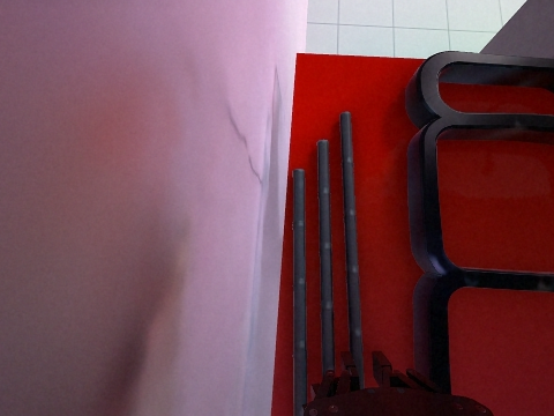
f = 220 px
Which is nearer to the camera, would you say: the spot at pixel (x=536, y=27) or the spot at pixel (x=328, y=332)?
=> The spot at pixel (x=328, y=332)
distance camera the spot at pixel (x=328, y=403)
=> Roughly 103mm
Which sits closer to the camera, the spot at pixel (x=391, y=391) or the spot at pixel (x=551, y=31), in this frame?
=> The spot at pixel (x=391, y=391)
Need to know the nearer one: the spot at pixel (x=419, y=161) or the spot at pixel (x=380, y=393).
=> The spot at pixel (x=380, y=393)
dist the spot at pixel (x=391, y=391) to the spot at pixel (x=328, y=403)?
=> Roughly 36mm
